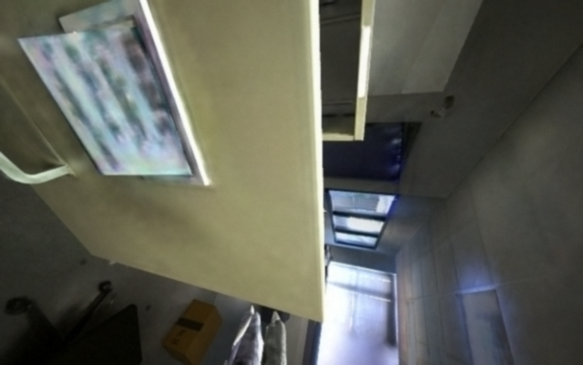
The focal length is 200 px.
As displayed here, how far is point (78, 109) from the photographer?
112 millimetres

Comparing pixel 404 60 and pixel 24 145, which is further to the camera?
pixel 404 60

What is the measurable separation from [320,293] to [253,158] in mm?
109

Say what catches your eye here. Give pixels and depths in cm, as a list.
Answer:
- paper note (79, 80): 10.2 cm
- chair (120, 334): 112.1 cm

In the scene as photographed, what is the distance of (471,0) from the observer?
84.2cm

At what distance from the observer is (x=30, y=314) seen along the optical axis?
1.044 m

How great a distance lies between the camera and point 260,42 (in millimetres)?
73

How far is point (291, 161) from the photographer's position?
0.310 feet

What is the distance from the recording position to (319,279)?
0.135 meters

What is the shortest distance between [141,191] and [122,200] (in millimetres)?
32

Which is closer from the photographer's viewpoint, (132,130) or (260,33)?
(260,33)

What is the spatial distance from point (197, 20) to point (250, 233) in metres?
0.111

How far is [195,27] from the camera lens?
3.05 inches

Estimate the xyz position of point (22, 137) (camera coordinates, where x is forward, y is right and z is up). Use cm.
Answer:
(16.1, -21.8, 3.7)

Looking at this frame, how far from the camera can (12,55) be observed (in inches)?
4.59

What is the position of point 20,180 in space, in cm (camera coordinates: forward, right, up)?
(13.9, -19.0, 0.2)

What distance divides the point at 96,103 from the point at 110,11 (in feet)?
0.159

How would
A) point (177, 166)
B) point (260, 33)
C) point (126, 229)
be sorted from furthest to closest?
point (126, 229)
point (177, 166)
point (260, 33)
